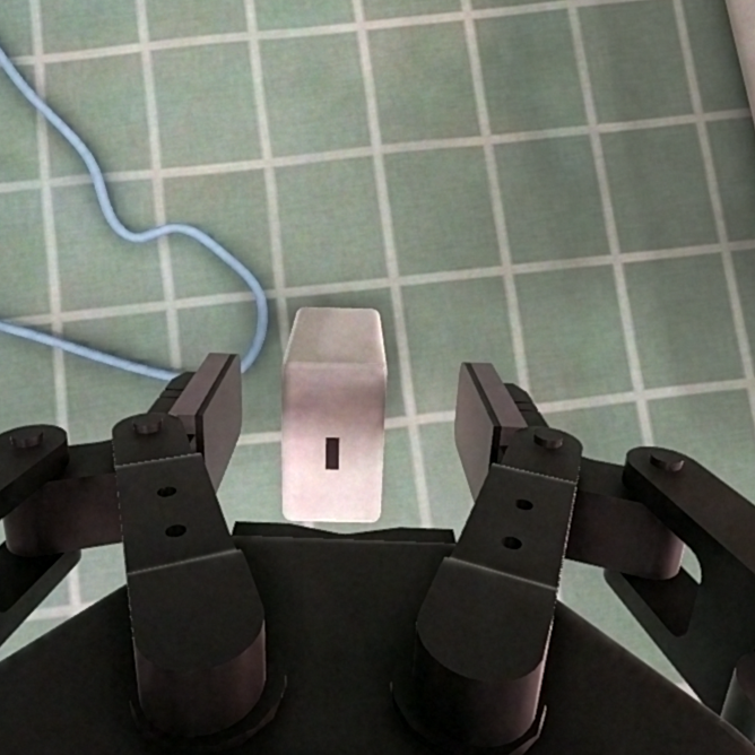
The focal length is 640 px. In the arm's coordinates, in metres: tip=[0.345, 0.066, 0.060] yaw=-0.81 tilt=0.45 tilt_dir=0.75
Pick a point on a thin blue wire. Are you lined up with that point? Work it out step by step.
Thin blue wire: pixel (31, 96)
Going straight down, the gripper lands at: (347, 403)
Offset right in the picture ≈ -0.114 m
Offset up in the picture ≈ 0.101 m
Picture right, in the arm's axes = (cos(yaw), sin(yaw)) = (cos(-0.81), sin(-0.81)) = (0.689, -0.724)
Picture up, in the arm's axes = (-sin(yaw), cos(yaw)) = (0.724, 0.689)
Move = offset right × picture right + offset up × picture up = -0.114 × (0.689, -0.724) + 0.101 × (0.724, 0.689) = (-0.005, 0.152) m
Goal = tip + move = (0.345, 0.066) + (-0.005, 0.152) = (0.340, 0.218) m
Distance to move = √((-0.005)² + 0.152²) = 0.152 m
Lined up (within 0.02 m)? 0.152 ≥ 0.02, so no
